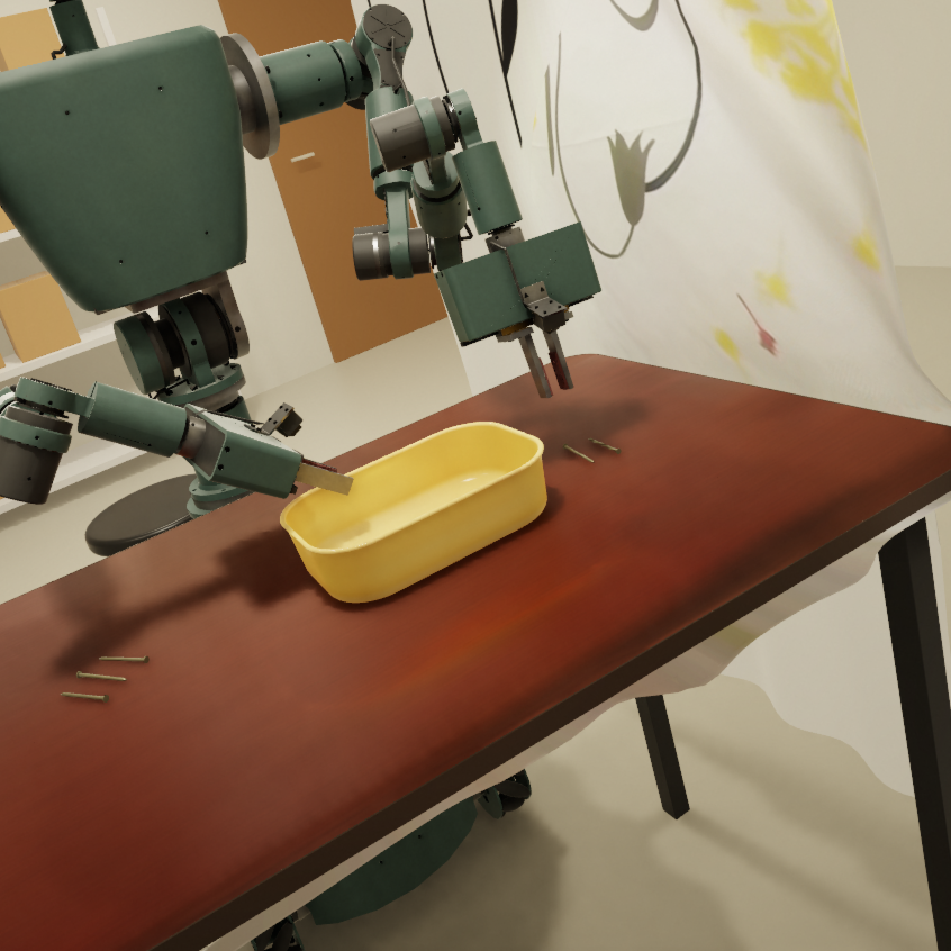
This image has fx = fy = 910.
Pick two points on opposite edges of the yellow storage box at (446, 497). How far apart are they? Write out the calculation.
Physical size ≈ 23.4 cm
Edges: (303, 563), (541, 455)
Apparent size = √((541 - 303)² + (563 - 455)²) = 261 px
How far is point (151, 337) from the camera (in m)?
1.207
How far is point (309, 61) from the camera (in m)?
1.237
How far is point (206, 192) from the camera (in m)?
1.163
